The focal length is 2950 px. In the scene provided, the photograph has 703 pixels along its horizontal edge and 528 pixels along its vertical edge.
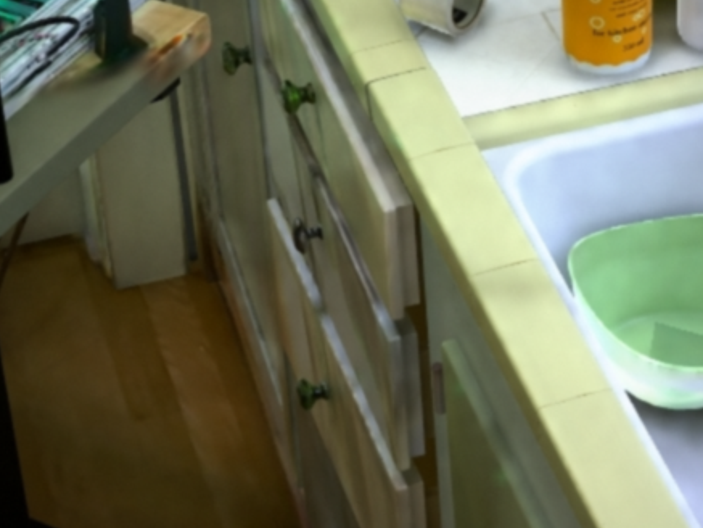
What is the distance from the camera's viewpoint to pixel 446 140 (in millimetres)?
2237

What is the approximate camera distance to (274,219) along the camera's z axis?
112.49 inches

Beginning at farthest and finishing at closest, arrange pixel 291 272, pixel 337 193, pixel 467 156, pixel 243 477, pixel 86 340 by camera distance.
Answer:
pixel 86 340
pixel 243 477
pixel 291 272
pixel 337 193
pixel 467 156

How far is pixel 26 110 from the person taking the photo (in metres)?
2.37

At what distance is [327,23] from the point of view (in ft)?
7.93

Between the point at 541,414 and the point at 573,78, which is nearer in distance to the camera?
the point at 541,414

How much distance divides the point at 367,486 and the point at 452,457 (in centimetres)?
32.3

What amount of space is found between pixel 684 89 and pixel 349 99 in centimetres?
32.8

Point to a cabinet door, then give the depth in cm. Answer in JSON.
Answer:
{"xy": [476, 448], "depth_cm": 224.6}

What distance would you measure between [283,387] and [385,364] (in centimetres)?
65.3

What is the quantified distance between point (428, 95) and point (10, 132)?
33.7cm

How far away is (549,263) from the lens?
2.15 m

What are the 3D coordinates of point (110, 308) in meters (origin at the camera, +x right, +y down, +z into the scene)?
(-0.294, 0.054, 3.592)

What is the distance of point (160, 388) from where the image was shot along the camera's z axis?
3.46 m

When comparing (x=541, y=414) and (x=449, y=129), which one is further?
(x=449, y=129)

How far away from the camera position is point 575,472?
1929 millimetres

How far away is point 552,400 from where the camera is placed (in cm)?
198.8

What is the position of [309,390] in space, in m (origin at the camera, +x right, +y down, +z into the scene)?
(-0.039, 0.117, 2.739)

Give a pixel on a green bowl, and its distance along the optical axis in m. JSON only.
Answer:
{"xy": [676, 343], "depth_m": 2.311}
